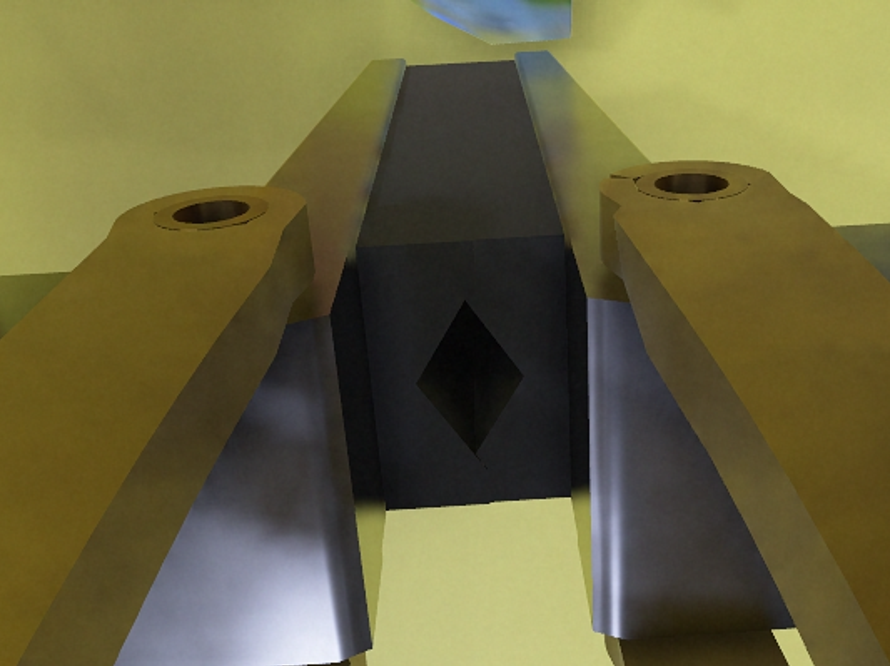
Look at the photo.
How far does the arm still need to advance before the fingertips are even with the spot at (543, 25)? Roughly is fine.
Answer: Close to 1 in.
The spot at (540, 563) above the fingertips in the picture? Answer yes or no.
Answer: No.
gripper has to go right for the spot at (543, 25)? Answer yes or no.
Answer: Yes.
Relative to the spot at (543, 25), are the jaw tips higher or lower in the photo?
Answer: The jaw tips are lower in the photo.
